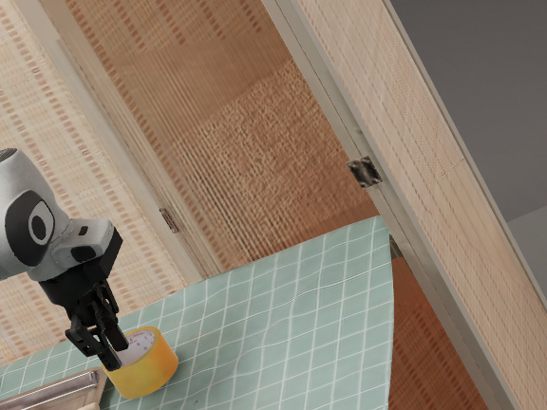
Please report the distance between the lens and the spot at pixel (186, 386). Answer in feet. Just the number.
=> 9.6
How far is the spot at pixel (234, 313) from where the picture was taken? Answer in feet. Just the number.
=> 9.9
depth from camera for the spot at pixel (328, 270)
Answer in feet. Just the number.
=> 9.8
Where along the depth axis is the spot at pixel (322, 302), counting from the camera? Answer in feet. Just the number.
=> 9.6
So how far is the spot at pixel (234, 313) from the spot at pixel (186, 386)? Answer in feet. Just the number.
=> 0.5
Estimate the camera's range to the spot at pixel (27, 191). Answer in feet. Just the number.
=> 9.1
Find the depth of the spot at pixel (1, 165). Answer in feet. Just the number.
=> 9.0
